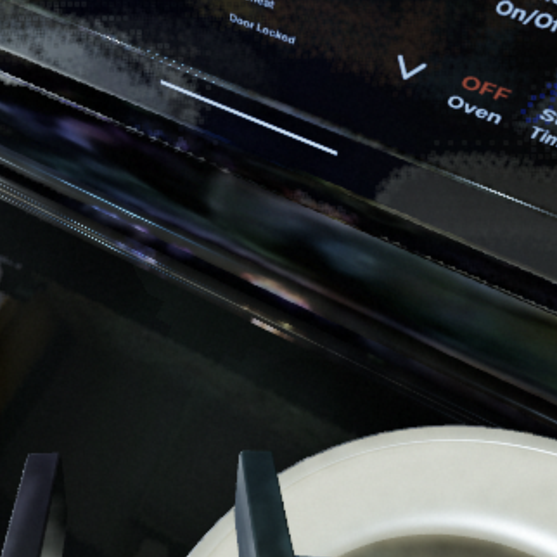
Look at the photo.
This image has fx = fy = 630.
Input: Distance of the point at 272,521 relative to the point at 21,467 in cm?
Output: approximately 26.8 cm
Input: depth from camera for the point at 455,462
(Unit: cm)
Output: approximately 31.8 cm
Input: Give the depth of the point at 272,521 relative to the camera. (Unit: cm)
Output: approximately 11.9 cm
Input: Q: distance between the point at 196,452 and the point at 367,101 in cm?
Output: approximately 21.7 cm
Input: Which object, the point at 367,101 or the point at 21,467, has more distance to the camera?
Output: the point at 21,467
